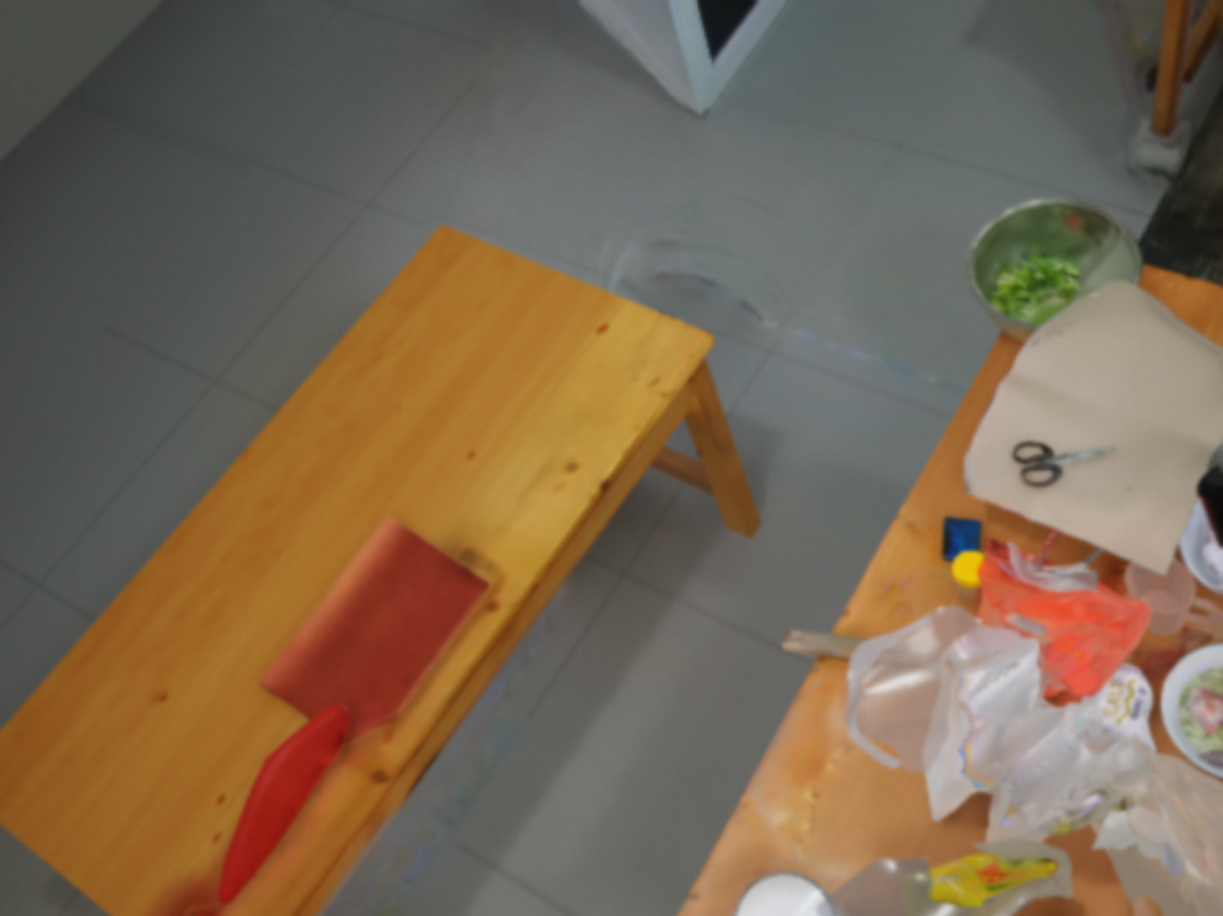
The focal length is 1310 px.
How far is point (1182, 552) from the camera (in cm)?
156.7
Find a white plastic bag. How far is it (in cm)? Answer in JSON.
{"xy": [932, 682], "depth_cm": 149.5}
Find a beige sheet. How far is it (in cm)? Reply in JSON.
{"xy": [1157, 428], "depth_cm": 160.4}
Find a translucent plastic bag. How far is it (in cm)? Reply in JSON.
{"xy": [1095, 783], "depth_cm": 131.6}
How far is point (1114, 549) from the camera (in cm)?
154.1
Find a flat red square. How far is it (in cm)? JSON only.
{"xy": [379, 623], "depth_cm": 193.6}
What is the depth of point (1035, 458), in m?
1.60
